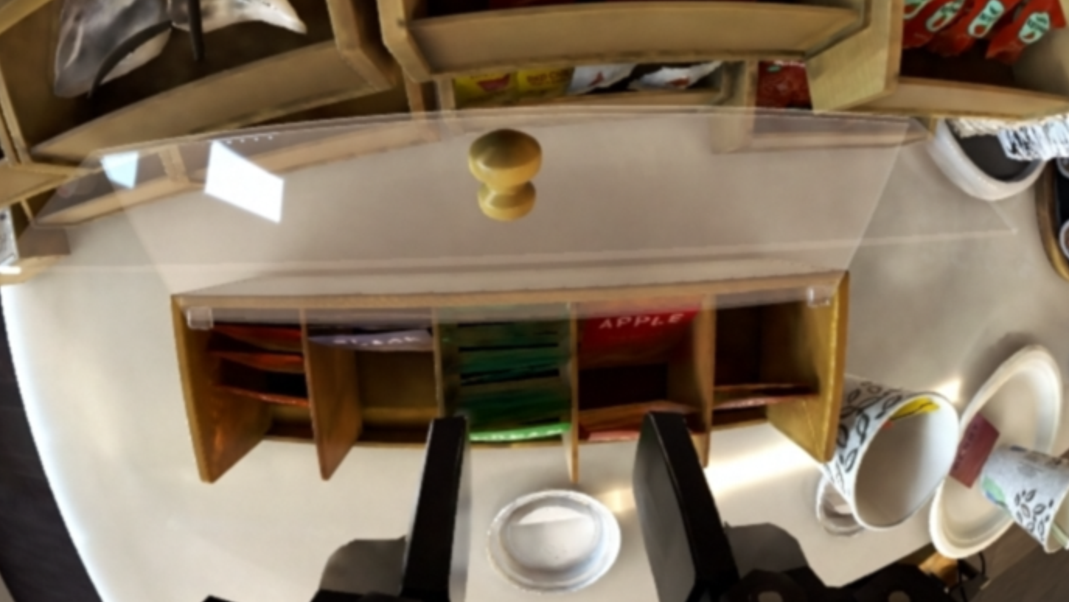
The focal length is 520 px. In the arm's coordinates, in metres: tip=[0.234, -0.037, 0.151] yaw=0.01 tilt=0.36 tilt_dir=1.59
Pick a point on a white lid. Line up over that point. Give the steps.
White lid: at (543, 537)
Where the gripper would land: (531, 319)
Gap right in the picture ≈ 0.012 m
Gap up in the picture ≈ -0.182 m
Picture right, in the arm's axes = (cos(yaw), sin(yaw)) = (cos(0.01), sin(0.01)) = (1.000, 0.010)
Picture up, in the arm's axes = (-sin(yaw), cos(yaw)) = (-0.010, 1.000)
Move = gap right × picture right + gap up × picture up = 0.012 × (1.000, 0.010) + (-0.182) × (-0.010, 1.000) = (0.014, -0.182) m
Target = tip + move = (0.234, -0.037) + (0.014, -0.182) = (0.248, -0.219) m
Distance to move = √(0.014² + (-0.182)²) = 0.183 m
Lined up to begin with (within 0.02 m)? 0.183 ≥ 0.02, so no
